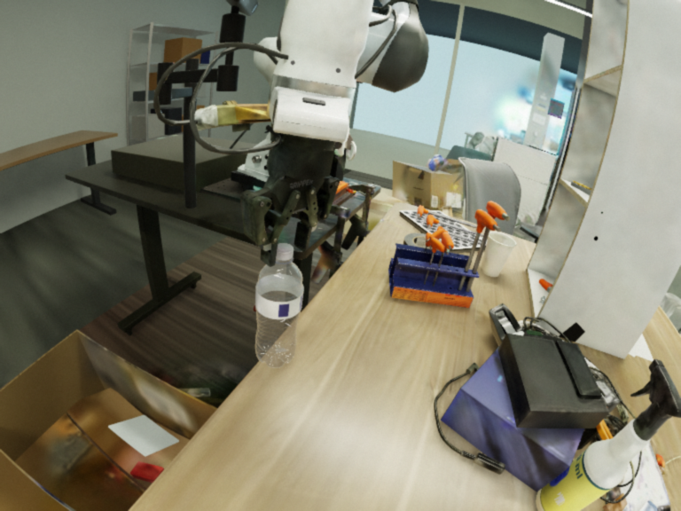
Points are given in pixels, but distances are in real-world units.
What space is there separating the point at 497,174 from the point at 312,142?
4.407ft

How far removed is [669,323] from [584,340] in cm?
63.4

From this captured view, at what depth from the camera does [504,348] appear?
1.446 ft

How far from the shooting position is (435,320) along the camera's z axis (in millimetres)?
650

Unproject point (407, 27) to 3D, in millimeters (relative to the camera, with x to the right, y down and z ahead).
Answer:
(79, -270, 311)

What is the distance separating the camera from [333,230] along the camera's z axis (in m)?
0.78

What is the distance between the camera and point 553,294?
61.0 cm

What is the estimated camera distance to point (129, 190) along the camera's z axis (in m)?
0.84

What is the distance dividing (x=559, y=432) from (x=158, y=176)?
1145mm

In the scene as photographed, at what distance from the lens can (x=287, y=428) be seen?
0.40 metres

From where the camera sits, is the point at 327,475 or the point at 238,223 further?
the point at 238,223

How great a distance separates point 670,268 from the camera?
1.469ft

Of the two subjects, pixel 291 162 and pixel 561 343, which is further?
pixel 561 343

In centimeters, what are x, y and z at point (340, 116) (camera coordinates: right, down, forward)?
(0.0, -11.8, 25.8)

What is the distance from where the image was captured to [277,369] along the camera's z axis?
1.597 ft

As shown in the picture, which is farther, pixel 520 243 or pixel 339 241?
pixel 520 243

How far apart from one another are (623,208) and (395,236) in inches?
26.03
